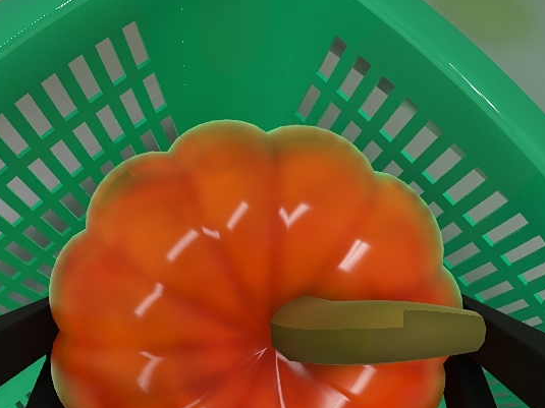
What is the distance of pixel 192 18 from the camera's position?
3.69 inches

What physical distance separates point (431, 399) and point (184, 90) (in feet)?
0.329

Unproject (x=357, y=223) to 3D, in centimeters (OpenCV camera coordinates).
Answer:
(1.4, 0.3, 6.3)

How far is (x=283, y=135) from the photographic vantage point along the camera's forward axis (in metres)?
0.072

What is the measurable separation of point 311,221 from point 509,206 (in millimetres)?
51

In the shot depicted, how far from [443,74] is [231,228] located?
53 mm

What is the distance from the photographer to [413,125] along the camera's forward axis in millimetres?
87

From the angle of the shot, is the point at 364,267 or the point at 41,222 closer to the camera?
the point at 364,267

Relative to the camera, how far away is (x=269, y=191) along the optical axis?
0.061 m

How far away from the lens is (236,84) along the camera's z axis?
0.381 feet

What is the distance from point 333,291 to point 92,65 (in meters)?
0.072

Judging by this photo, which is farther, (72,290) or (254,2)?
(254,2)

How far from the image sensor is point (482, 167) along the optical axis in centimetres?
7.9

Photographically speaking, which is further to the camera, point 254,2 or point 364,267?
point 254,2

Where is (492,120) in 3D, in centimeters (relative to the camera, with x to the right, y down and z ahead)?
(4.5, -1.7, 7.1)

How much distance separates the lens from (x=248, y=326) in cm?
6.2

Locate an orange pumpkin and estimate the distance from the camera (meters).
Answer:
(170, 343), 0.056 meters

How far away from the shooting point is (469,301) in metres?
0.074
